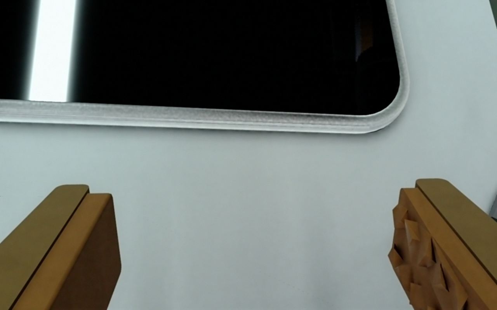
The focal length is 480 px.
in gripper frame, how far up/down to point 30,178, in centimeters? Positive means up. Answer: -2.0
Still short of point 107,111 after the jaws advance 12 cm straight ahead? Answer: no
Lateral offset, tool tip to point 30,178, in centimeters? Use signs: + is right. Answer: -5.7
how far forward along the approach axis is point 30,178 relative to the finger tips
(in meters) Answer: 0.061
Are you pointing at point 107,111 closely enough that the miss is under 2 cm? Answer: no
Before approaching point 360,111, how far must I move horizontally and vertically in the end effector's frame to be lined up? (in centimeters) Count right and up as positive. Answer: [3.7, -1.0]
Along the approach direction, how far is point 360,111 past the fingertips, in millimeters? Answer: 88
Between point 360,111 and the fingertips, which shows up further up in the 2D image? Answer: point 360,111
